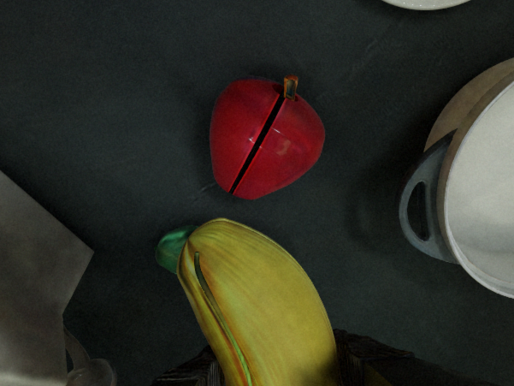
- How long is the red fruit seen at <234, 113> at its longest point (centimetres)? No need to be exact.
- 5 cm
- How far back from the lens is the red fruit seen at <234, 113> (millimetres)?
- 205 mm
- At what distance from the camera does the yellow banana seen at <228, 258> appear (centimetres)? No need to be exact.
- 11 cm
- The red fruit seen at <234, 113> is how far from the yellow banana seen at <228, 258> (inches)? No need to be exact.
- 4 in
